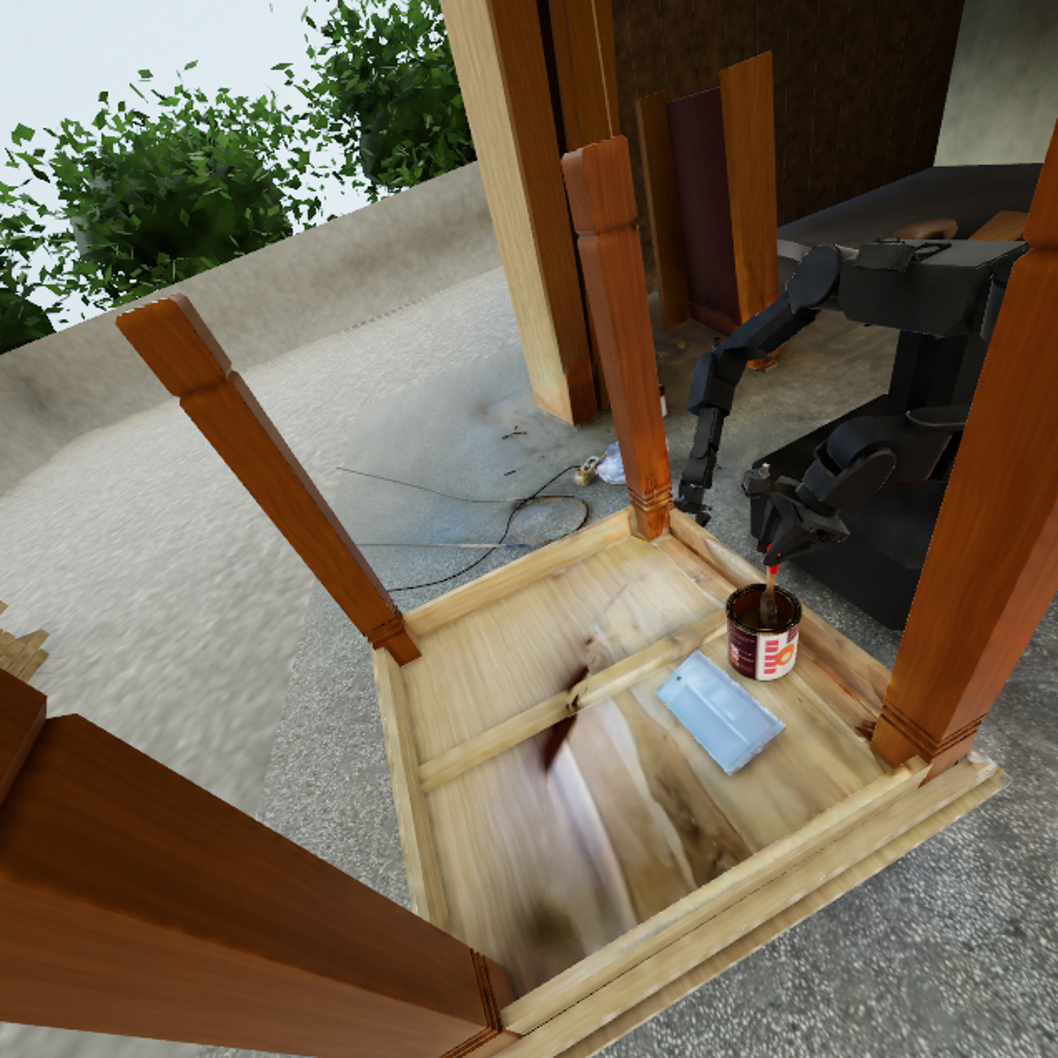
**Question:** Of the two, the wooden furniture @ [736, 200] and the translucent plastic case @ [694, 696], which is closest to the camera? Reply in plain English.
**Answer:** The translucent plastic case.

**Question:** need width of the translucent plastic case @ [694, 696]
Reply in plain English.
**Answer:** 10.5 cm or so.

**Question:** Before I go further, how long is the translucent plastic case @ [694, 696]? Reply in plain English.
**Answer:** Roughly 17.6 cm at its longest.

